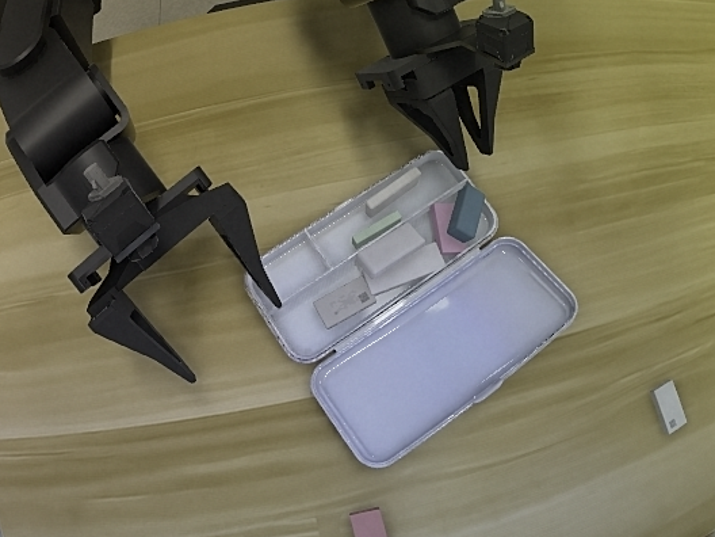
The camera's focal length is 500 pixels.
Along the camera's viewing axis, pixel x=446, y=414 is thirty-four centimetres out.
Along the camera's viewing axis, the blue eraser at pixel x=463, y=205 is thirty-eight centimetres out.
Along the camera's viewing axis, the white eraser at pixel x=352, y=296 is thirty-eight centimetres out.
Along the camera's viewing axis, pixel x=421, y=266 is thirty-eight centimetres out.
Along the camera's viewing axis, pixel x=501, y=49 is twenty-four centimetres out.
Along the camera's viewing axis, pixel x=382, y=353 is thirty-seven centimetres out.
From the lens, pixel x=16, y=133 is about twenty-three centimetres away.
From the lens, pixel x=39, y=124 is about twenty-four centimetres away.
